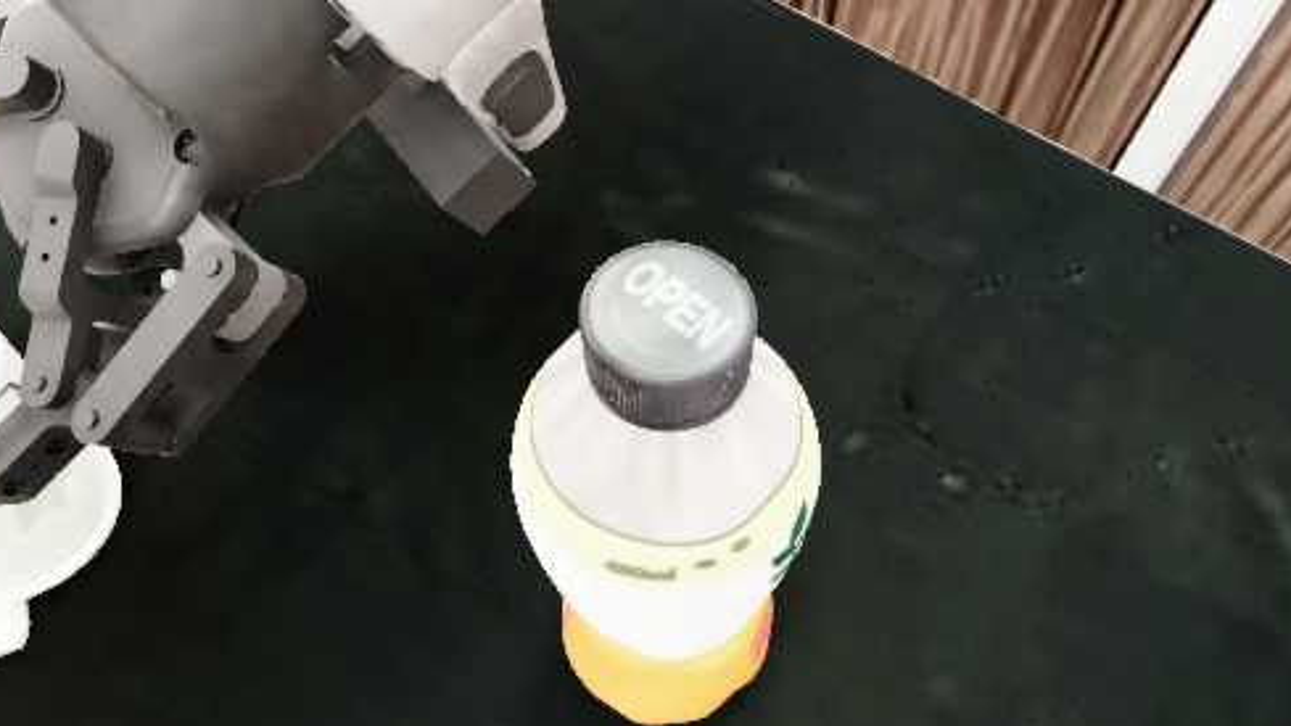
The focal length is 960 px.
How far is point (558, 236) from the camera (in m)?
0.400
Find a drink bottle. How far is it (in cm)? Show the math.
Location: (595, 508)
Endpoints: (522, 524), (805, 532)
Span in the image = √((805 − 522)² + (532 − 524)²) = 283 px
Real span ≈ 5.9 cm
Depth = focal length × real span ÷ span in the image = 960 × 5.9 ÷ 283 = 20.0 cm
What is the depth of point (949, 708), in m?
0.329
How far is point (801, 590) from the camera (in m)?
0.343
